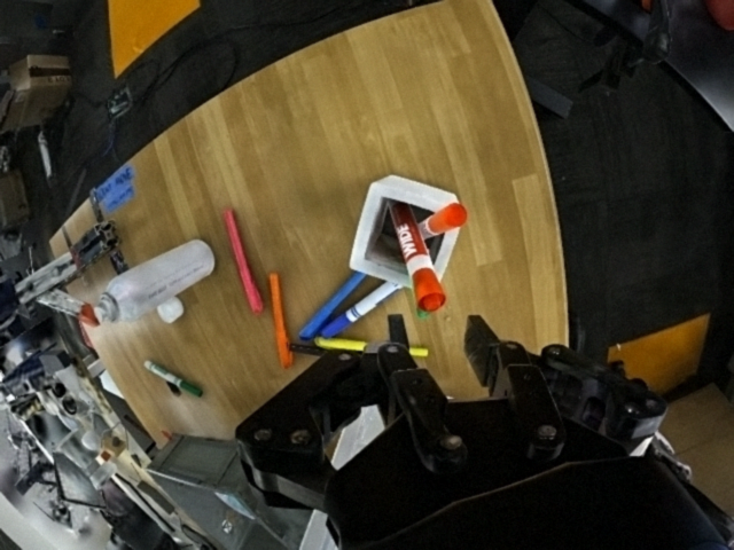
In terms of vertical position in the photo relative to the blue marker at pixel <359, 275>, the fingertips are further down.
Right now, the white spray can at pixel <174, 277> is 0.28 metres from the gripper tips.
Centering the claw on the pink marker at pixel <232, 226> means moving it 0.20 metres to the left and 0.03 metres up.
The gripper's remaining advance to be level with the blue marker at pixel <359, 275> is 0.17 metres.
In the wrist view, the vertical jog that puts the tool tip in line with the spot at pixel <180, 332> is 0.13 metres down.
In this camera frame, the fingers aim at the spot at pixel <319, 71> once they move up.
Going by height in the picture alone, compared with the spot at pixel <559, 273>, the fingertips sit lower.
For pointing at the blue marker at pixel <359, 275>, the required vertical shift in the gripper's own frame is down.
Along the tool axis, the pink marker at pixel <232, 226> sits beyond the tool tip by 0.19 metres.
